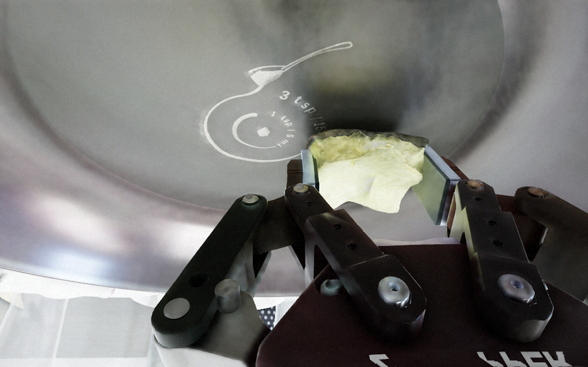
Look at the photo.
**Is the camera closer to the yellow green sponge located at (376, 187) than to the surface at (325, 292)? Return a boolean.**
False

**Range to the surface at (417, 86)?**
The surface at (417, 86) sits about 14.0 centimetres away.

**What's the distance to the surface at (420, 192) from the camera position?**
It's roughly 15.5 centimetres from the lens.

